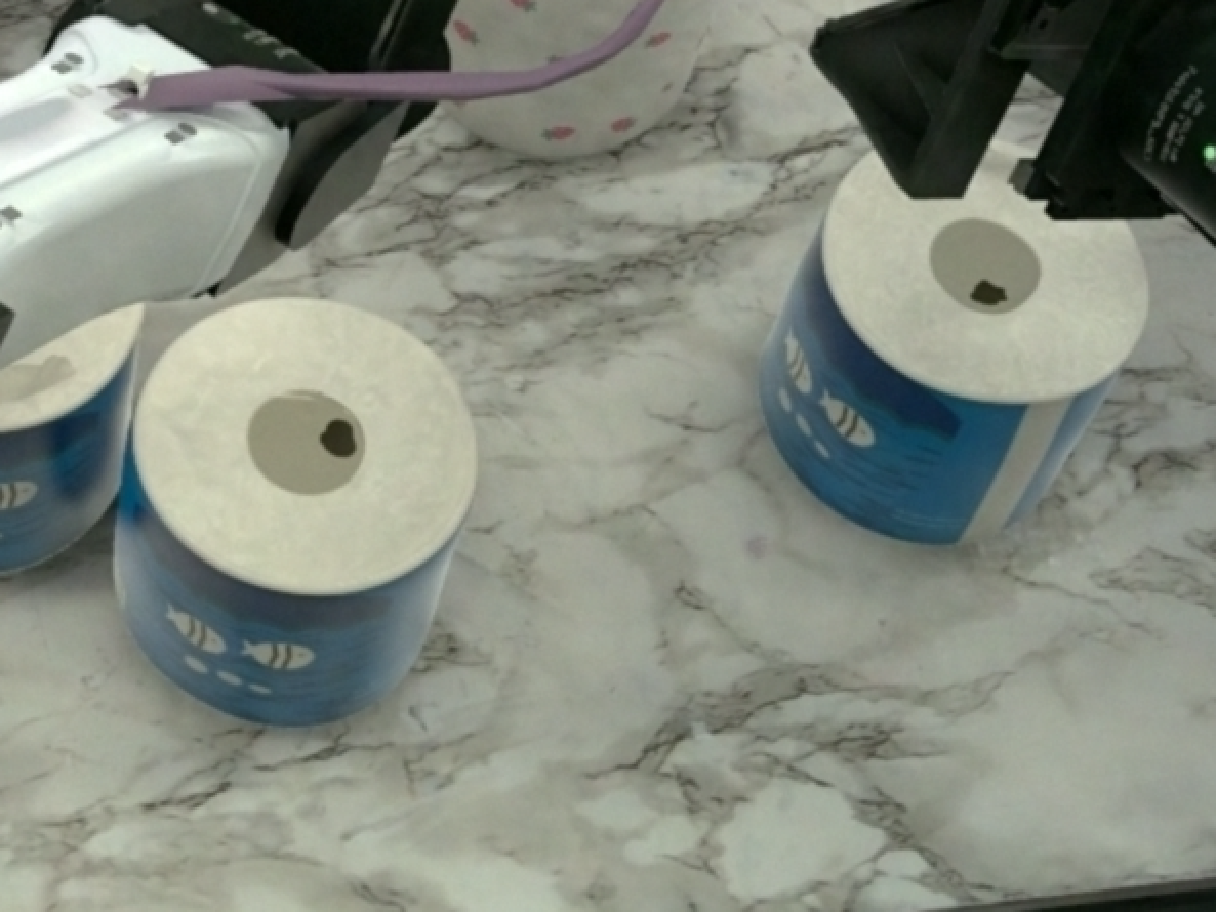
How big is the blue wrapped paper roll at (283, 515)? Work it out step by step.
Physical span ≈ 14.5 cm
Edges: (218, 711), (353, 305)
Apparent span = √((353 − 218)² + (711 − 305)²) = 428 px
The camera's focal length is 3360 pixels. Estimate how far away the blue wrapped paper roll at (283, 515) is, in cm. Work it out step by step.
Distance from the camera = focal length × physical span ÷ apparent span = 3360 × 14.5 ÷ 428 = 113.8 cm
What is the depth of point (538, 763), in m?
1.143
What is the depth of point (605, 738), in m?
1.151
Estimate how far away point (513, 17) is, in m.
1.212
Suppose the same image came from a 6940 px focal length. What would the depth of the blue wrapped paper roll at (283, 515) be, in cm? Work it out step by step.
Distance from the camera = focal length × physical span ÷ apparent span = 6940 × 14.5 ÷ 428 = 235.1 cm
